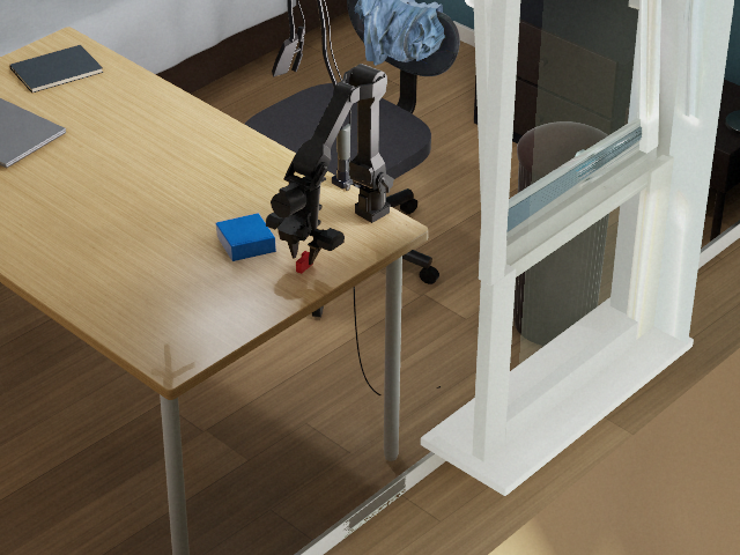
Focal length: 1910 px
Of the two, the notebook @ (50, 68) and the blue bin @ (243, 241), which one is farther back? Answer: The notebook.
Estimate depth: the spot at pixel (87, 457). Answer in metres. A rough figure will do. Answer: 5.0 m.
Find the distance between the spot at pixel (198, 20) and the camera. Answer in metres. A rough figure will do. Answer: 6.1 m.
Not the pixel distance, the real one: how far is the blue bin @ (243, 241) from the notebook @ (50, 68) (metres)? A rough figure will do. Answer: 1.0 m.
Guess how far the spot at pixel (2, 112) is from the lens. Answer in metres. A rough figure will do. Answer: 5.0 m.
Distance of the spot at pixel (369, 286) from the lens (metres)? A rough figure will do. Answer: 5.6 m.
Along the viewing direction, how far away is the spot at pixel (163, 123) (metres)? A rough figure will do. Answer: 5.0 m.
